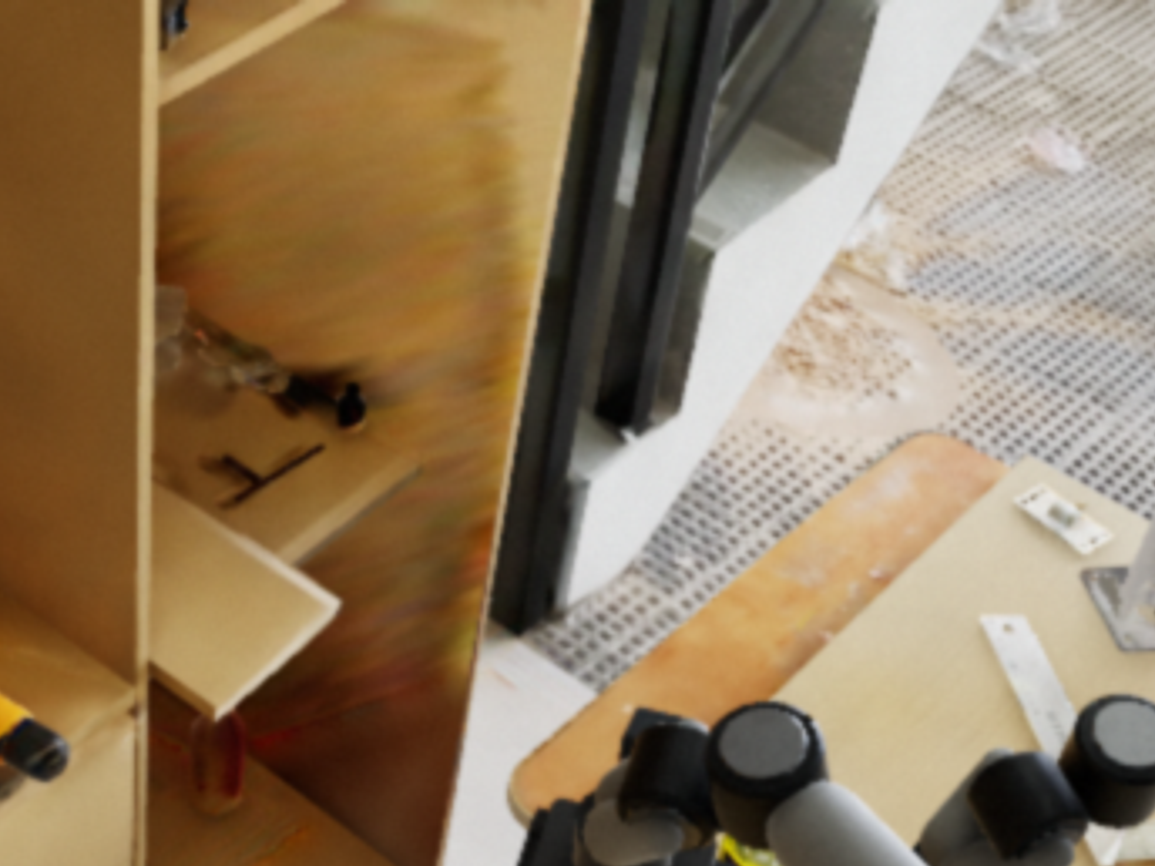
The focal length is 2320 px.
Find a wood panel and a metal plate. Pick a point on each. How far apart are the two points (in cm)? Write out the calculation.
Wood panel: pixel (193, 629), depth ≈ 189.2 cm
Metal plate: pixel (1066, 518), depth ≈ 192.1 cm
Gap across the image ≈ 72.6 cm
Depth gap = 192.1 − 189.2 = 2.9 cm
Straight-line distance = √(gap across the image² + depth gap²) = √(72.6² + 2.9²) = 72.7 cm
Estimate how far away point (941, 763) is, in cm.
173.5
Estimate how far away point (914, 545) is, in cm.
193.1
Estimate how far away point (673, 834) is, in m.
1.265
